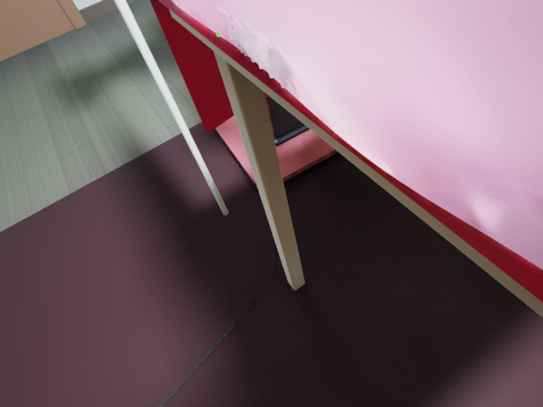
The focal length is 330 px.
**Taking 2000 millimetres as the threshold, is pixel 214,132 beyond it from the camera?**
No.

**Which object, pixel 192,261 or pixel 96,69, has more distance to the camera? Reply in plain English.**
Of pixel 192,261 and pixel 96,69, the more distant from the viewpoint is pixel 96,69.

**Which sits further from the lens, pixel 516,328 or pixel 170,120? Reply in plain English.**
Of pixel 170,120 and pixel 516,328, the camera is farther from pixel 170,120.

